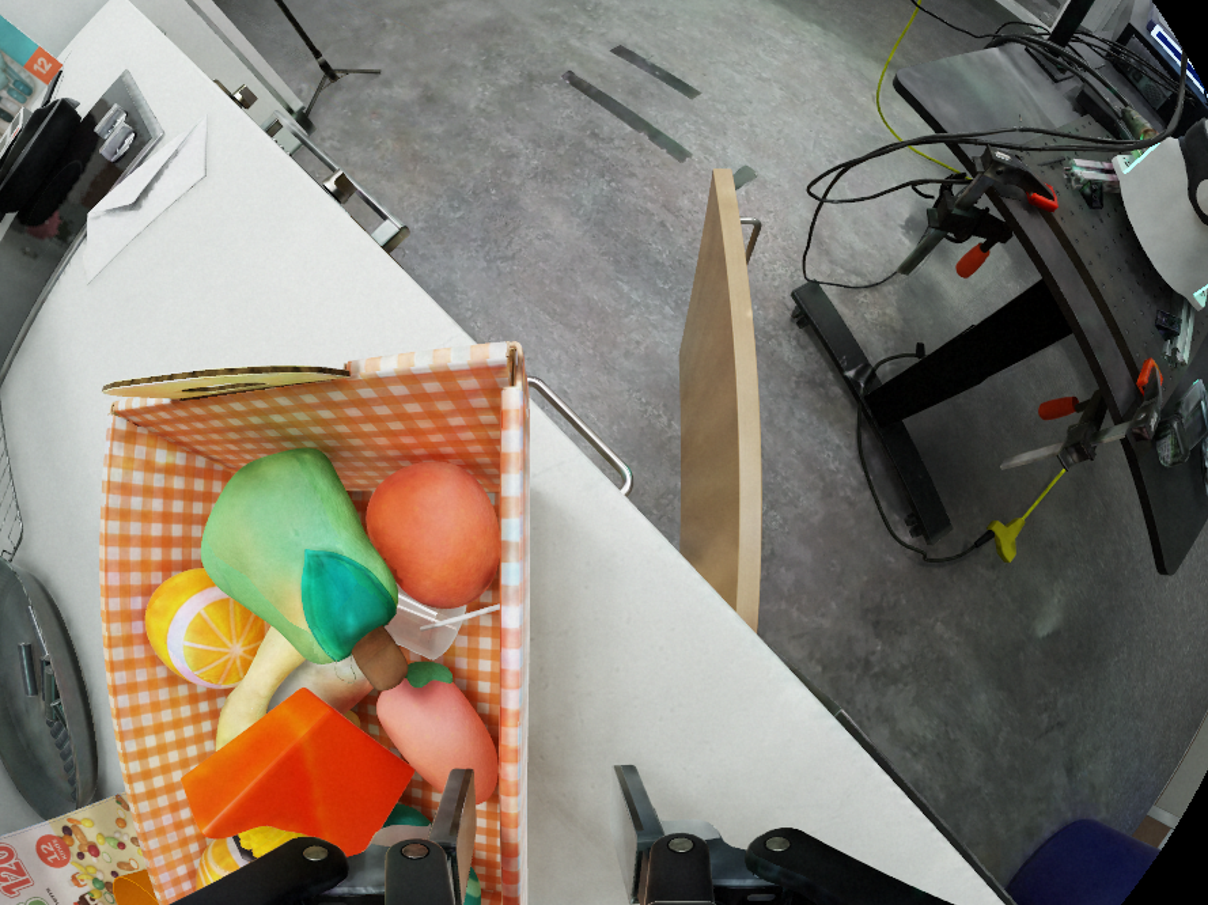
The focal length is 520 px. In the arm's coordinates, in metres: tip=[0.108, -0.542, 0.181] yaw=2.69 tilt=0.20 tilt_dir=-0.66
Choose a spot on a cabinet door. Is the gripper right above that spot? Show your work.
Cabinet door: at (722, 426)
Going straight down, the gripper lands at: (579, 699)
Offset right in the picture ≈ 0.110 m
Offset up in the picture ≈ 0.168 m
Picture right, in the arm's axes = (cos(yaw), sin(yaw)) = (cos(2.69), sin(2.69)) = (-0.900, 0.436)
Picture up, in the arm's axes = (-sin(yaw), cos(yaw)) = (-0.436, -0.900)
Move = offset right × picture right + offset up × picture up = 0.110 × (-0.900, 0.436) + 0.168 × (-0.436, -0.900) = (-0.172, -0.103) m
New position = tip + move = (0.108, -0.542) + (-0.172, -0.103) = (-0.064, -0.645) m
Distance to move = √((-0.172)² + (-0.103)²) = 0.200 m
Lined up (within 0.02 m)? 0.200 ≥ 0.02, so no
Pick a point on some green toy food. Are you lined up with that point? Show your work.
Green toy food: at (295, 519)
Going straight down, the gripper lands at: (579, 699)
Offset right in the picture ≈ -0.081 m
Offset up in the picture ≈ 0.077 m
Picture right, in the arm's axes = (cos(yaw), sin(yaw)) = (cos(2.69), sin(2.69)) = (-0.900, 0.436)
Picture up, in the arm's axes = (-sin(yaw), cos(yaw)) = (-0.436, -0.900)
Move = offset right × picture right + offset up × picture up = -0.081 × (-0.900, 0.436) + 0.077 × (-0.436, -0.900) = (0.039, -0.105) m
New position = tip + move = (0.108, -0.542) + (0.039, -0.105) = (0.147, -0.647) m
Distance to move = √(0.039² + (-0.105)²) = 0.112 m
Lined up (within 0.02 m)? 0.112 ≥ 0.02, so no
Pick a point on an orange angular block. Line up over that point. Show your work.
Orange angular block: at (299, 767)
Going straight down, the gripper lands at: (579, 699)
Offset right in the picture ≈ -0.086 m
Offset up in the picture ≈ -0.011 m
Picture right, in the arm's axes = (cos(yaw), sin(yaw)) = (cos(2.69), sin(2.69)) = (-0.900, 0.436)
Picture up, in the arm's axes = (-sin(yaw), cos(yaw)) = (-0.436, -0.900)
Move = offset right × picture right + offset up × picture up = -0.086 × (-0.900, 0.436) + (-0.011) × (-0.436, -0.900) = (0.082, -0.028) m
New position = tip + move = (0.108, -0.542) + (0.082, -0.028) = (0.190, -0.570) m
Distance to move = √(0.082² + (-0.028)²) = 0.087 m
Lined up to begin with (within 0.02 m)? 0.087 ≥ 0.02, so no
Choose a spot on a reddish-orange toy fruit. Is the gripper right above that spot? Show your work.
Reddish-orange toy fruit: at (424, 502)
Going straight down, the gripper lands at: (579, 699)
Offset right in the picture ≈ -0.046 m
Offset up in the picture ≈ 0.086 m
Picture right, in the arm's axes = (cos(yaw), sin(yaw)) = (cos(2.69), sin(2.69)) = (-0.900, 0.436)
Picture up, in the arm's axes = (-sin(yaw), cos(yaw)) = (-0.436, -0.900)
Move = offset right × picture right + offset up × picture up = -0.046 × (-0.900, 0.436) + 0.086 × (-0.436, -0.900) = (0.004, -0.097) m
New position = tip + move = (0.108, -0.542) + (0.004, -0.097) = (0.112, -0.639) m
Distance to move = √(0.004² + (-0.097)²) = 0.097 m
Lined up (within 0.02 m)? 0.097 ≥ 0.02, so no
